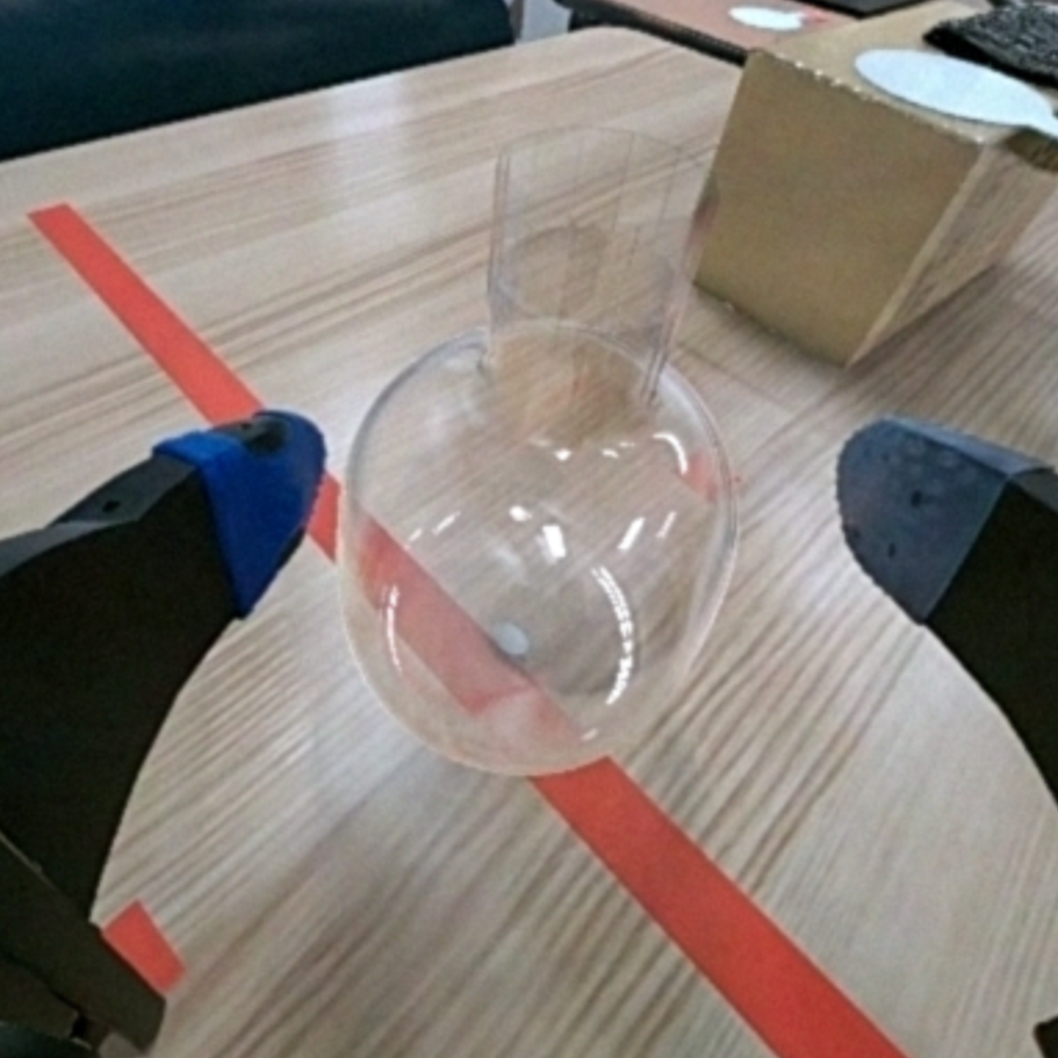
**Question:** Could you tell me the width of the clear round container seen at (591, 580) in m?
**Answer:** Around 0.076 m.

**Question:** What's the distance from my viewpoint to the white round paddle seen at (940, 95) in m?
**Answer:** Around 0.243 m.

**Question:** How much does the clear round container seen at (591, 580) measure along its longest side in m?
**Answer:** Around 0.127 m.

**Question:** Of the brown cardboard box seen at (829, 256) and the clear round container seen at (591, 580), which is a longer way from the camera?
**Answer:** The brown cardboard box.

